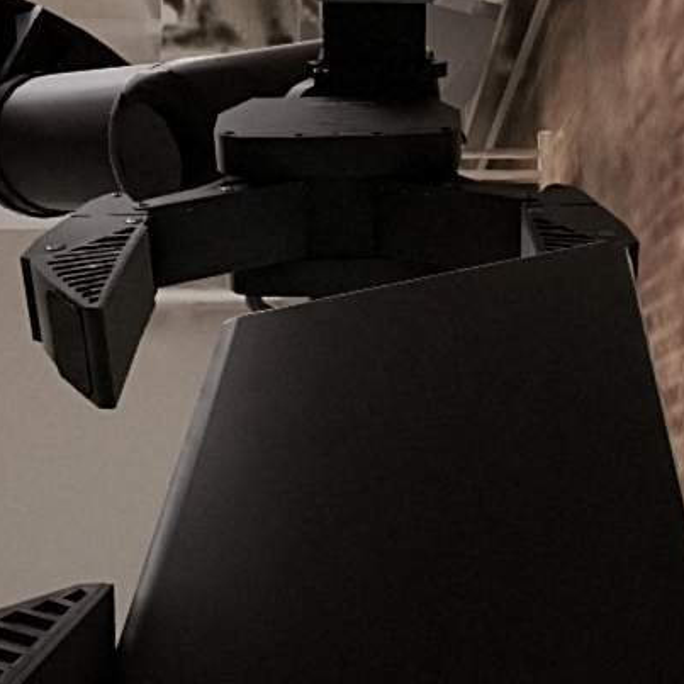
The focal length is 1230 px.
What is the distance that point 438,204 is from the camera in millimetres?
384

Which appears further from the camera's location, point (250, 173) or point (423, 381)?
point (250, 173)

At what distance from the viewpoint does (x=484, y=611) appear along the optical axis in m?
0.152

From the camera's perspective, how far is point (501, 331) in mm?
220

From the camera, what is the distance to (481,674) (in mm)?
142

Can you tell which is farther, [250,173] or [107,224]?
[250,173]

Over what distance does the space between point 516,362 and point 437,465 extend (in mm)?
35

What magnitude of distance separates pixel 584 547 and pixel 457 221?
0.229 meters

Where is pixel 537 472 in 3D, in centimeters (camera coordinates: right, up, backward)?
(2.9, -1.9, -17.9)

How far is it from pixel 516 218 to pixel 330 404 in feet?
0.608

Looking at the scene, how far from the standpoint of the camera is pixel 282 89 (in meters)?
0.552

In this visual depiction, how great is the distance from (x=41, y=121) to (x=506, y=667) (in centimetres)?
55.3

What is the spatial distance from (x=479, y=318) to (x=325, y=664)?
9.4cm

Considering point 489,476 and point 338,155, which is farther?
point 338,155

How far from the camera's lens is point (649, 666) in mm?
141

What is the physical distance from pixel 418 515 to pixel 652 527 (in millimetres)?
32

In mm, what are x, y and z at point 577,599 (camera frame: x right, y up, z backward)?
(30, -32, -153)

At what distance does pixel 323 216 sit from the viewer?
1.307 ft

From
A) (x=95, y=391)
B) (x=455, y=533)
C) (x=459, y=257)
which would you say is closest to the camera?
(x=455, y=533)

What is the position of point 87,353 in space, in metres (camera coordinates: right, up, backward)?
(-0.062, -0.003, -0.307)

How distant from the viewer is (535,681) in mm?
141

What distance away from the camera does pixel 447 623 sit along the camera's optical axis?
151 millimetres

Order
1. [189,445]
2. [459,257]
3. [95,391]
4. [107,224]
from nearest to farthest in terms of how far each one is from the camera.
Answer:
[189,445]
[95,391]
[107,224]
[459,257]
